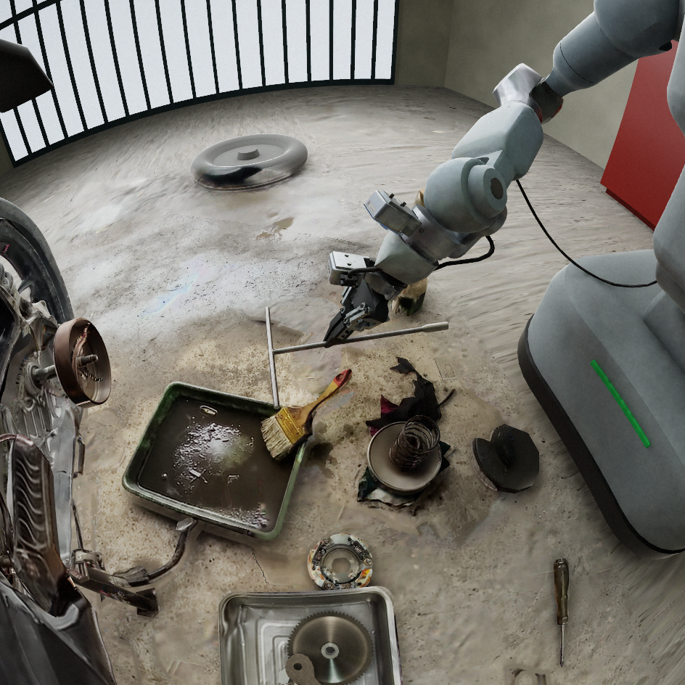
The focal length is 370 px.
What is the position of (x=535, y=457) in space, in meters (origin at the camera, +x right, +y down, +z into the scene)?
(0.350, 0.206, 0.581)

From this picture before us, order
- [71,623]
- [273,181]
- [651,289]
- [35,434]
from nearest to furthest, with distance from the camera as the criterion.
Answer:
[71,623] < [35,434] < [651,289] < [273,181]

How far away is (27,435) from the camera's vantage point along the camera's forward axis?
1.081 feet

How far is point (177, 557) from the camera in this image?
44.4cm

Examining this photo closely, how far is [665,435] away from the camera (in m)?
0.35

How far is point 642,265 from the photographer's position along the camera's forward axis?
22.48 inches

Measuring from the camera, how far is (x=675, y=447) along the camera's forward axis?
338mm

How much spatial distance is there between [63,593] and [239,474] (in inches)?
16.63

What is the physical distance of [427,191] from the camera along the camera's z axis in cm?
40.7

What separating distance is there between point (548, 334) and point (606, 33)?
489 mm

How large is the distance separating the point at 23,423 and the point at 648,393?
2.713 feet

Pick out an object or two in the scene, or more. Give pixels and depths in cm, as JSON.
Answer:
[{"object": "green oil tray", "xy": [214, 431], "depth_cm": 62.6}, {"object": "wheel", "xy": [253, 168], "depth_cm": 121.4}, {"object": "brown drum", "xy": [88, 382], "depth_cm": 41.2}, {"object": "paintbrush", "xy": [277, 440], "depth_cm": 59.5}, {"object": "toothed metal disc", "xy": [306, 633], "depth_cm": 40.8}]

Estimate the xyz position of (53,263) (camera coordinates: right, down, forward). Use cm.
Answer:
(-55.6, -15.6, 54.6)

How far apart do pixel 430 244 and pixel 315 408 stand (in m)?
0.32

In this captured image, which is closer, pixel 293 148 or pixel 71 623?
pixel 71 623

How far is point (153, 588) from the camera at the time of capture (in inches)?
17.35

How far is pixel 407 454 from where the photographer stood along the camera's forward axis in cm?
53.1

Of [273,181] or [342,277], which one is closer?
[342,277]
